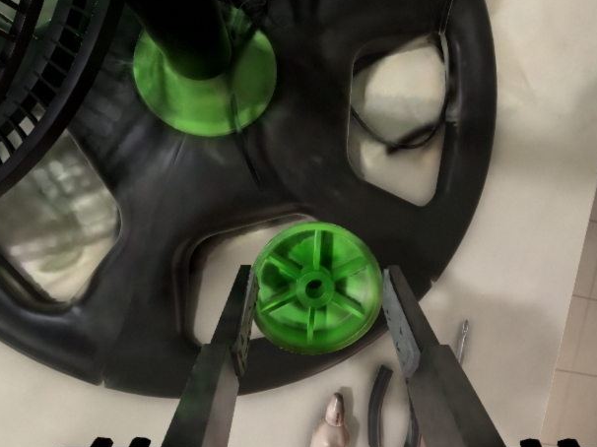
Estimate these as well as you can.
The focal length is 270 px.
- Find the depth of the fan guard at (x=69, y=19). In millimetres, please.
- 164 mm
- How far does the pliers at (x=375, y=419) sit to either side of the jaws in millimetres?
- right: 60 mm
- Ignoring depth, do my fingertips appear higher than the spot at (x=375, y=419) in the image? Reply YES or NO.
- YES
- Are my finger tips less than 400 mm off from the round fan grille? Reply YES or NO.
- YES
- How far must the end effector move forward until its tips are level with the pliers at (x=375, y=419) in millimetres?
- 18 mm
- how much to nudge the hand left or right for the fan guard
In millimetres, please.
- left: 151 mm
